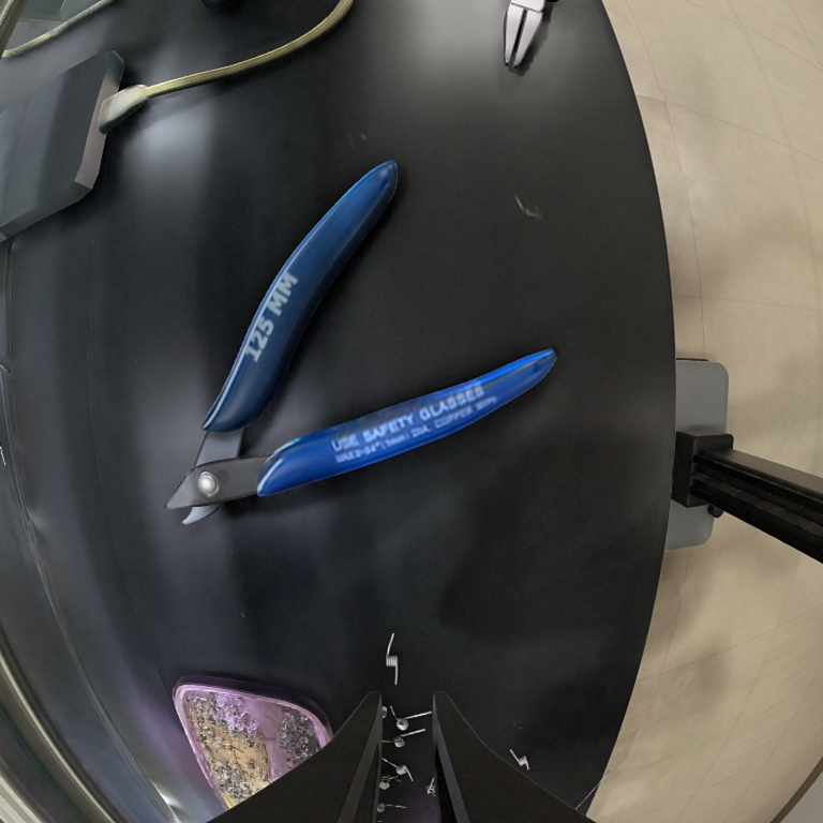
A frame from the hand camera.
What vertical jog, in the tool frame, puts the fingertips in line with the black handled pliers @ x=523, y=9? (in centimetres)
up: 22.3 centimetres
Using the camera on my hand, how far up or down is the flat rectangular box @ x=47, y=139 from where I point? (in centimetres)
up: 18.9 centimetres
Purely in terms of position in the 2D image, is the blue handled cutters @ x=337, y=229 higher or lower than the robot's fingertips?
higher
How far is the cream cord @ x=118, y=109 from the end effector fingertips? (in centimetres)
22.1 centimetres
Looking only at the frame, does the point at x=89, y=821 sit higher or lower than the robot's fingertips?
lower
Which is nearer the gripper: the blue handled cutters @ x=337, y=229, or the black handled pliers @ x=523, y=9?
the blue handled cutters
